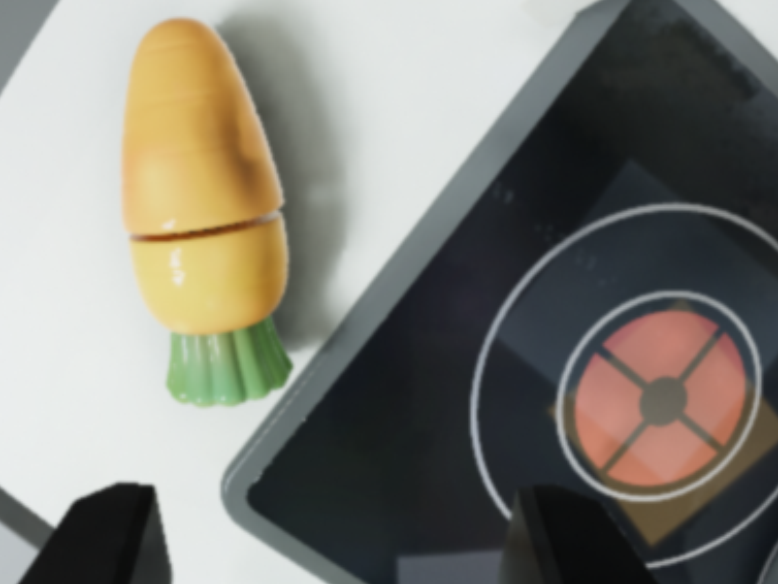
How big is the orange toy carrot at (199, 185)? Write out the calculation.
True span ≈ 8.6 cm
Opposite edges: (184, 16), (219, 404)
Span in the image = sqrt((219 - 184)^2 + (404 - 16)^2) = 390 px
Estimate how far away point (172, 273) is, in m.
0.160
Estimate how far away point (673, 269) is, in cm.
18.6
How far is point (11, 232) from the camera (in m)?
0.197
